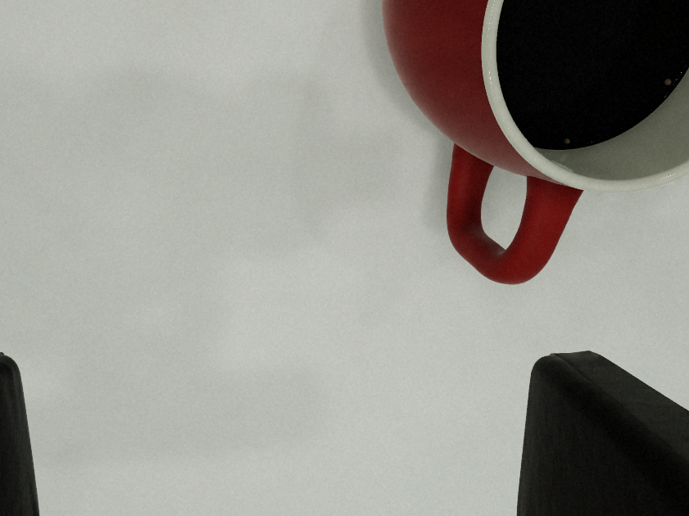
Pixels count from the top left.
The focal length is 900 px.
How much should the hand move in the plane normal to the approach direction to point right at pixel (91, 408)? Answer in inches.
2.8 inches to the left / 4.2 inches down
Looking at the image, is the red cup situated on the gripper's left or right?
Right
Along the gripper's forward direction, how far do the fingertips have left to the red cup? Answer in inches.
6.2 inches
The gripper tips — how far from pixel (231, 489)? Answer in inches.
9.9 inches
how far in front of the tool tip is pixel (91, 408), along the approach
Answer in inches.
7.6 inches
